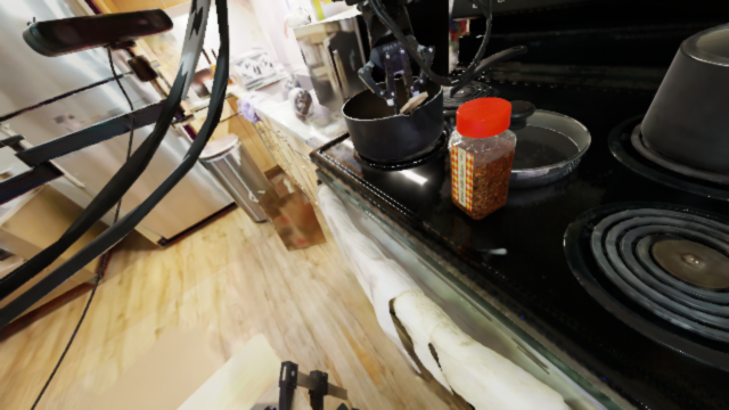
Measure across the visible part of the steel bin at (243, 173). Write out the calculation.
Real span ≈ 29.8 cm
Edges: (226, 192), (257, 165)
Apparent span = √((257 − 226)² + (192 − 165)²) = 41 px
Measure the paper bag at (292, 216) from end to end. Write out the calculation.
Real span ≈ 37.7 cm
Edges: (283, 197), (308, 246)
Apparent span = √((308 − 283)² + (246 − 197)²) = 55 px
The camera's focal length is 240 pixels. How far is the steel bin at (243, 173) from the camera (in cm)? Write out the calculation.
Depth = focal length × real span / apparent span = 240 × 29.8 / 41 = 174.4 cm
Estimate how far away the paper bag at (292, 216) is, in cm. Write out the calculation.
Depth = focal length × real span / apparent span = 240 × 37.7 / 55 = 164.5 cm
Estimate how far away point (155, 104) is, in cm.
38.2
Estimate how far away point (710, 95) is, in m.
0.257
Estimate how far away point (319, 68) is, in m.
0.863
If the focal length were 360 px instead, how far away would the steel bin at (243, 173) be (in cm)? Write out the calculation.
Depth = focal length × real span / apparent span = 360 × 29.8 / 41 = 261.7 cm
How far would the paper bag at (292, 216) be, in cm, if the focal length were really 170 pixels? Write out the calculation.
Depth = focal length × real span / apparent span = 170 × 37.7 / 55 = 116.5 cm
